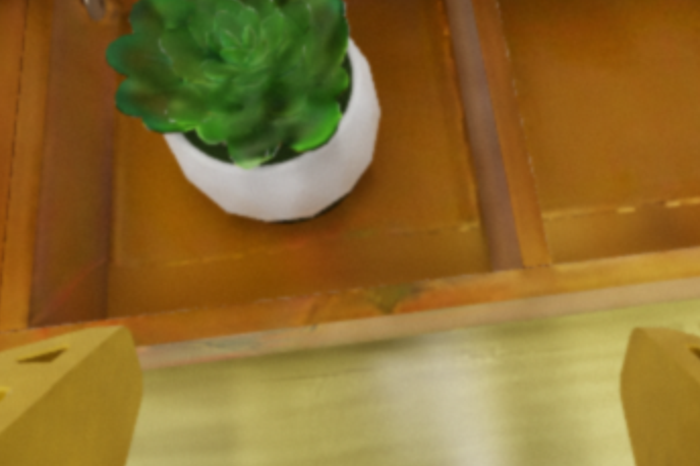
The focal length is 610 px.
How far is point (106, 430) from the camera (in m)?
0.085
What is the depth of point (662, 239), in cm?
19.3
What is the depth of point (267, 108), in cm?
14.2
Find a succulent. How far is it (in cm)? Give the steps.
Pixel: (253, 123)
Endpoints: (129, 115), (364, 57)
Size in the image = √((364 − 129)² + (115 − 57)²) = 242 px
Physical size ≈ 5.9 cm
Distance from the camera = focal length × physical size / size in the image = 610 × 5.9 / 242 = 14.9 cm
